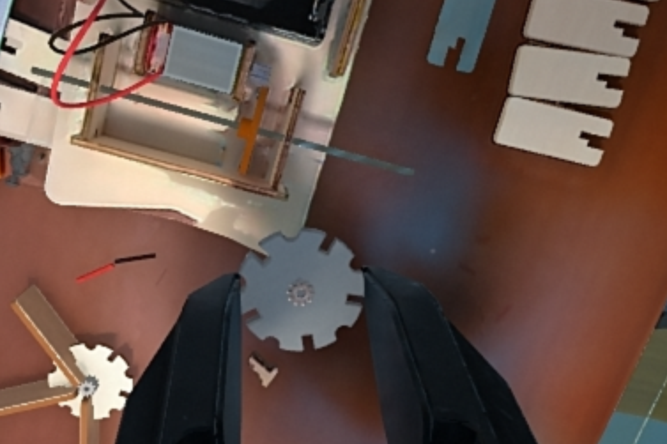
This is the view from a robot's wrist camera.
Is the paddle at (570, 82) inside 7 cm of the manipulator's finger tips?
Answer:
Nope
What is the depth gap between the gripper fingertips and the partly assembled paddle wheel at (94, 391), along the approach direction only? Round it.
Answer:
Roughly 3 cm
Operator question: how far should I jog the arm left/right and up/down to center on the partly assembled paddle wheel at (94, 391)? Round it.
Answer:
Left: 6 cm and down: 7 cm
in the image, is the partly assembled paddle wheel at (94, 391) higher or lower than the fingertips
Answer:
Lower
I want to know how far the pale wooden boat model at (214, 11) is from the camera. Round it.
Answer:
Roughly 16 cm
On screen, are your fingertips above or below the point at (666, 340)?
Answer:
Above
